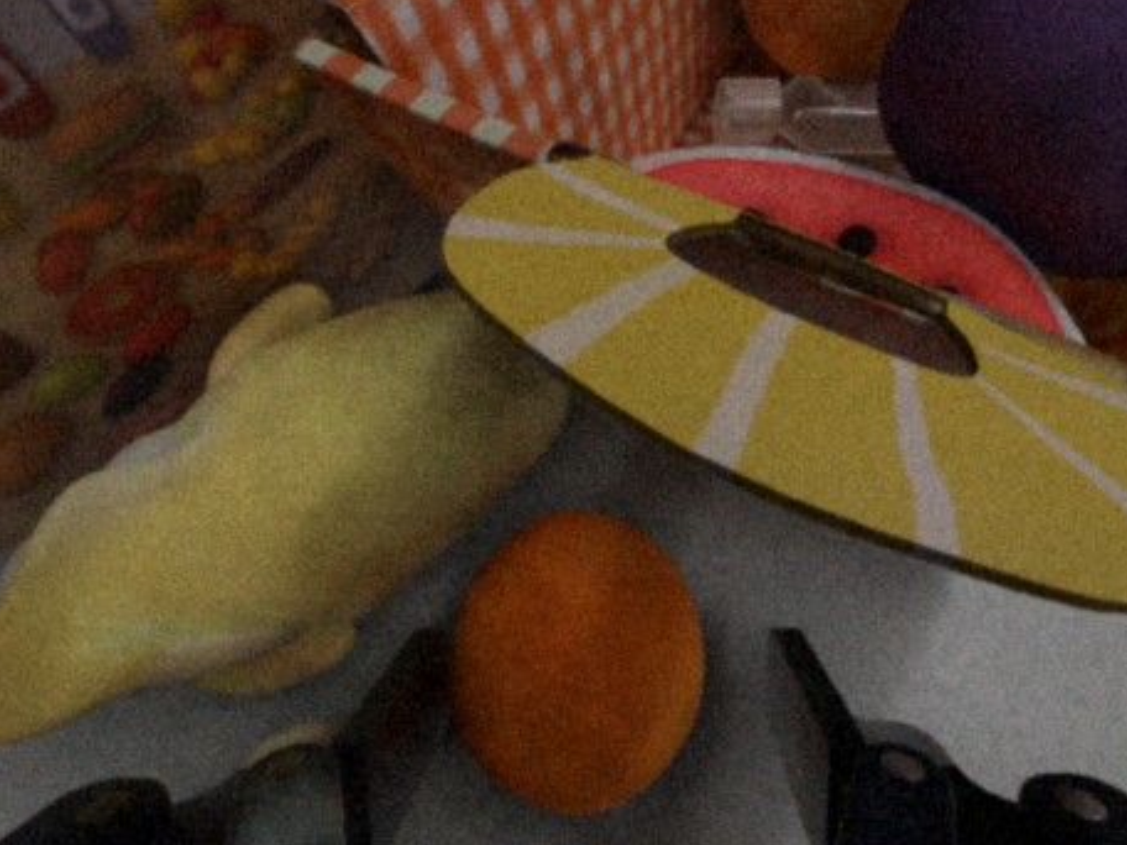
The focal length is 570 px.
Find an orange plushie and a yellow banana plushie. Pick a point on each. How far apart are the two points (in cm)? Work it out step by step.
Orange plushie: pixel (594, 628), depth ≈ 10.9 cm
Yellow banana plushie: pixel (260, 495), depth ≈ 10.2 cm
Difference in the image plane ≈ 6.5 cm
Depth difference = 10.9 − 10.2 = 0.7 cm
Distance = √(difference in the image plane² + depth difference²) = √(6.5² + 0.7²) = 6.5 cm
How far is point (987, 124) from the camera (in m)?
0.116
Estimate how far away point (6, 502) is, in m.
0.117
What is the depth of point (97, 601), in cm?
9.2
